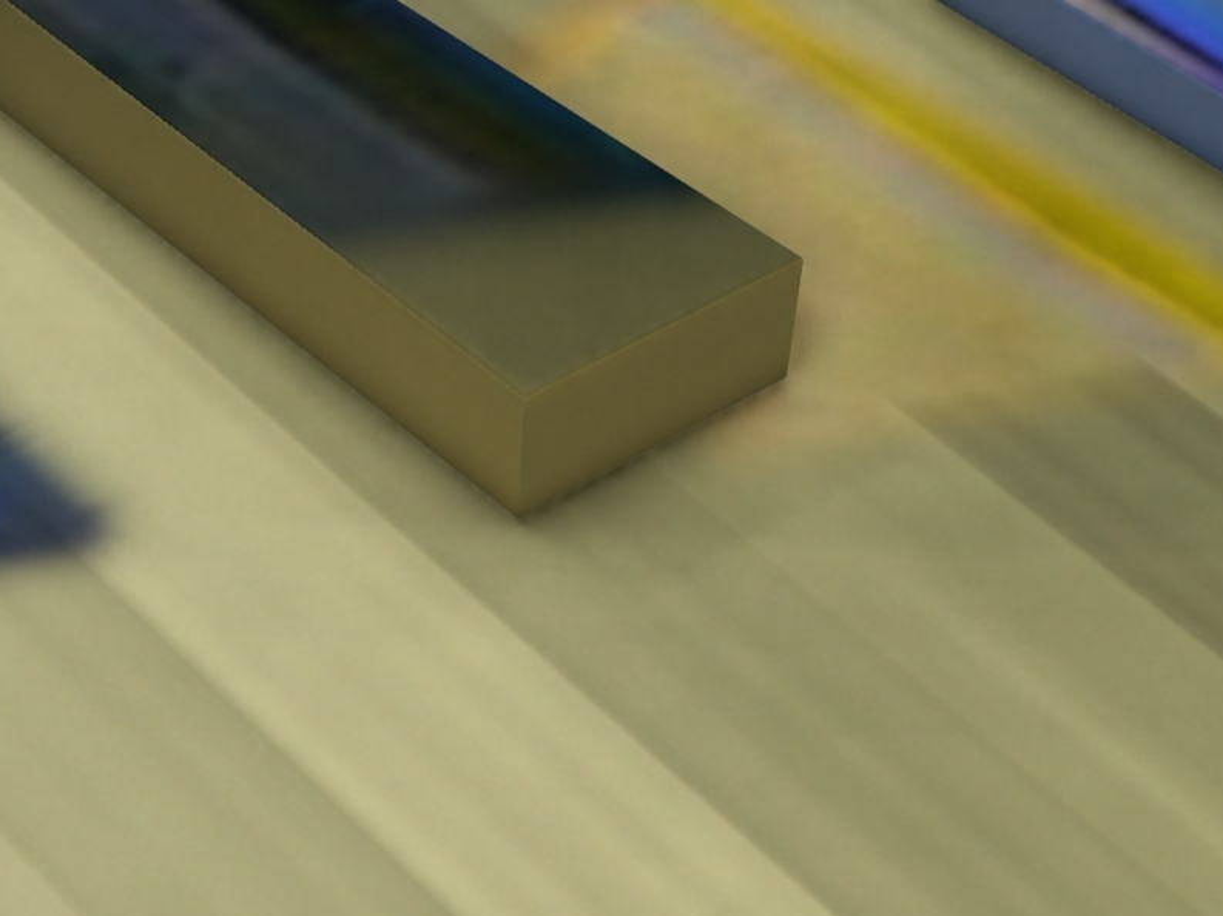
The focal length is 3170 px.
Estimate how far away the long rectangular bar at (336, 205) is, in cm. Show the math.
Real size ~ 4.0 cm
Opposite edges: (253, 311), (465, 43)
Size in the image = sqrt((465 - 253)**2 + (311 - 43)**2) = 342 px
Distance from the camera = focal length * real size / size in the image = 3170 * 4.0 / 342 = 37.1 cm
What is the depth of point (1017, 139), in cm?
39.6
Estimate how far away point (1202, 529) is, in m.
0.353
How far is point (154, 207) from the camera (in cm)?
36.7
